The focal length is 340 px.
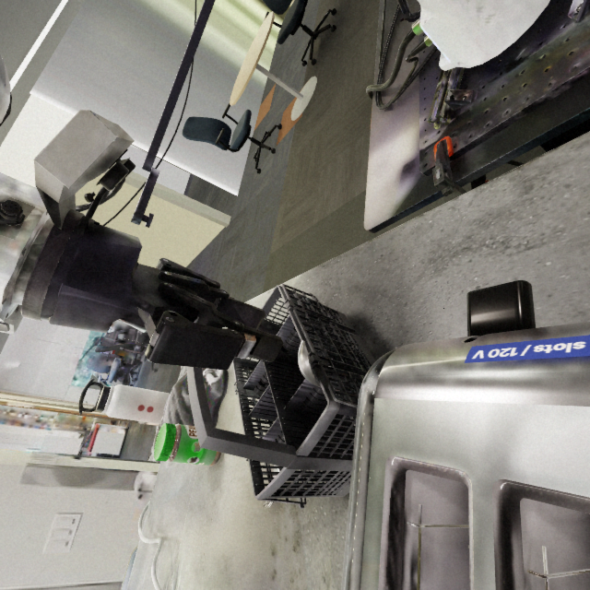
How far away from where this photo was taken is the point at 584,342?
0.371 feet

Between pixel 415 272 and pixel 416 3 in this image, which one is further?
pixel 416 3

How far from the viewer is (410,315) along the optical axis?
1.367 ft

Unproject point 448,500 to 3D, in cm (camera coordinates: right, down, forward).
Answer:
(7.5, 10.0, 16.8)

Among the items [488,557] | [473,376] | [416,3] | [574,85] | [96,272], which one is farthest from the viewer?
[416,3]

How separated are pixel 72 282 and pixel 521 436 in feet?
0.766

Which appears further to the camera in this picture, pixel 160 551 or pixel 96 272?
pixel 160 551

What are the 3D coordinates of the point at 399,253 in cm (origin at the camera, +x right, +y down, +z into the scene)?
(14.3, -5.7, 46.8)

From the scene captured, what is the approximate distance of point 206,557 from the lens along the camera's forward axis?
0.647 meters

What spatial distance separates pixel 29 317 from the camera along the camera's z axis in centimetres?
21.4

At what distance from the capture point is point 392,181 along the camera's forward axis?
25.25 inches

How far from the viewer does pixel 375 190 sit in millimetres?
677

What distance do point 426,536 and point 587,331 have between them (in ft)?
0.366

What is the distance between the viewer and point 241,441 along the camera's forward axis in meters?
0.303

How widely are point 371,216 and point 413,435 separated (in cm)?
56.6

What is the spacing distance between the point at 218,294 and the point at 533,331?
23.3 centimetres

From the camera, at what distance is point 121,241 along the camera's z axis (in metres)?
0.228

